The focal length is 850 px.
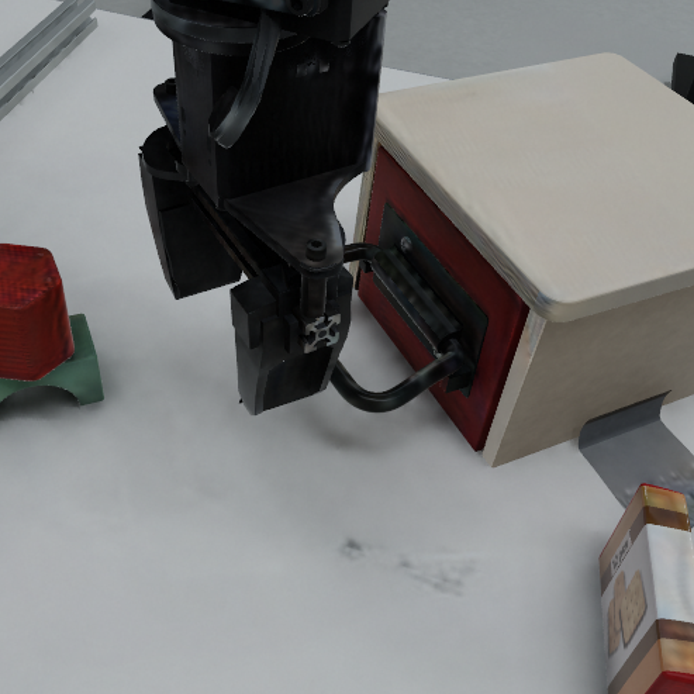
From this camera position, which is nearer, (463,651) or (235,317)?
(235,317)

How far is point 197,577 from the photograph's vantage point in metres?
0.321

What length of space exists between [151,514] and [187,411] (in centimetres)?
5.7

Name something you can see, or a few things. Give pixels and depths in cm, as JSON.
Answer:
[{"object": "red hexagonal block", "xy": [13, 320], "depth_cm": 32.0}, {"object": "wooden drawer box", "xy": [584, 213], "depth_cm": 33.6}]

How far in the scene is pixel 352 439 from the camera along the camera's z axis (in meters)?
0.379

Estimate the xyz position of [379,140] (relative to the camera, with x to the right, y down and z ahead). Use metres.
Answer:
(0.014, -0.090, 0.378)

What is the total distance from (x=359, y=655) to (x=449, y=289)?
152 millimetres

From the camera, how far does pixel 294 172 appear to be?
9.03 inches

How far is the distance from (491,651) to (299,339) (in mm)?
158

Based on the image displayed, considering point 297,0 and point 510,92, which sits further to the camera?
point 510,92

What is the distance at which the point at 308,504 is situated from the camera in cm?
35.1

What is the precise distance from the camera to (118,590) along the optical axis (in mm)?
314

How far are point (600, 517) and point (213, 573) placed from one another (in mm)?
163

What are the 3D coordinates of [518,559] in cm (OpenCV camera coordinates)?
(6.8, 8.5, 34.2)

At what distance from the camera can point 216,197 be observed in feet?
0.740

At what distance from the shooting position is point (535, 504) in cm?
36.3

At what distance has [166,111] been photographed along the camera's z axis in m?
0.254

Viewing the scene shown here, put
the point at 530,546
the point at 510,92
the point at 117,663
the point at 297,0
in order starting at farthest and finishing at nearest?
the point at 510,92 > the point at 530,546 > the point at 117,663 > the point at 297,0
